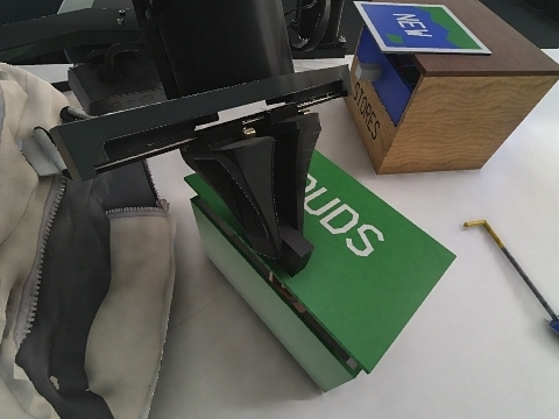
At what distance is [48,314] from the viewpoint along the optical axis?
0.215 m

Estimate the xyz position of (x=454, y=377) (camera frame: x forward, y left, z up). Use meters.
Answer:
(0.254, -0.149, -0.143)

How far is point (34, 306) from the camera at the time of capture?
211 mm

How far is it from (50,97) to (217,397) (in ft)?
0.938

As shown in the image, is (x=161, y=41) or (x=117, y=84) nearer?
(x=161, y=41)

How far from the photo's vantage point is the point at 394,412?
0.236m

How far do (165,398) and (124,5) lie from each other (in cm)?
76.7

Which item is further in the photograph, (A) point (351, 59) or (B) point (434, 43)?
(A) point (351, 59)

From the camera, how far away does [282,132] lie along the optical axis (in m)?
0.151

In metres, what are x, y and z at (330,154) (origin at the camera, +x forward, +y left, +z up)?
(0.405, -0.068, 0.074)

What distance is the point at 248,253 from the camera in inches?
12.03

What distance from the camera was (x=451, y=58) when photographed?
0.292 m

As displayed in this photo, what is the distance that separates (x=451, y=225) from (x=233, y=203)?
0.289 m

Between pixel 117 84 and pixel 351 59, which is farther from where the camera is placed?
pixel 351 59

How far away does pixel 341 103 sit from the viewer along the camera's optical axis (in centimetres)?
47.6

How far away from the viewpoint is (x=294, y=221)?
17.1 centimetres

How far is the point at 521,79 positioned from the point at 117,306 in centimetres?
42.6
